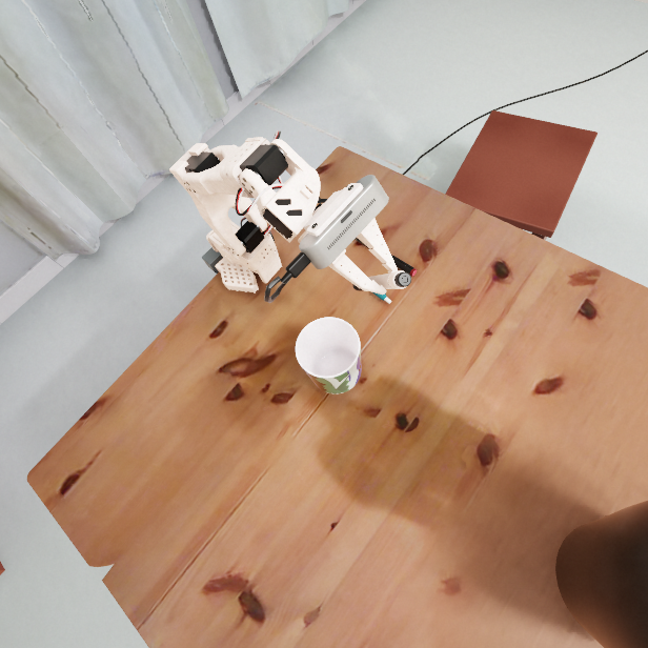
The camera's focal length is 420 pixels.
Tell me the distance from the camera to the white marker @ (x=399, y=278). Give it in centimetres. A rough figure will do. Tell me briefly.

Around 38 cm.

Tell me the distance from the camera to point (x=16, y=24). Give it in centimetres. A rough figure will do. Tell me briefly.

Around 124 cm.

Tell me the distance from the camera to point (x=234, y=397). Give it in centimetres. A rough figure will do. Tell me briefly.

Around 62 cm.

